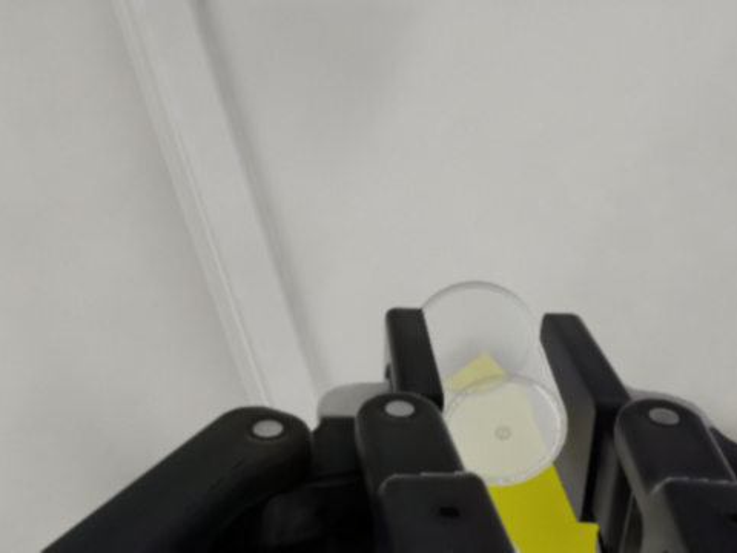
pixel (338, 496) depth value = 4.7 inches.
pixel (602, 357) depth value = 5.9 inches.
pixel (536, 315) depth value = 9.7 inches.
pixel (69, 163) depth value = 13.5 inches.
